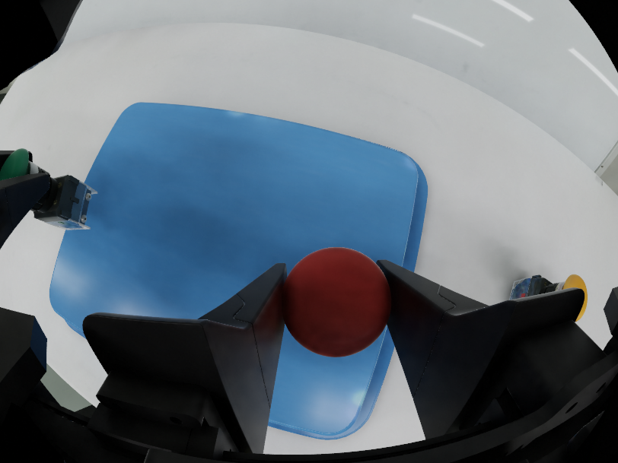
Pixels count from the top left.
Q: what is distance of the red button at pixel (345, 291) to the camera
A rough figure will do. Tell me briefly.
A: That's 0.09 meters.
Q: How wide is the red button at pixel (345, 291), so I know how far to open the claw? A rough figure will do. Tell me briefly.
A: About 0.04 meters, judging by the image.
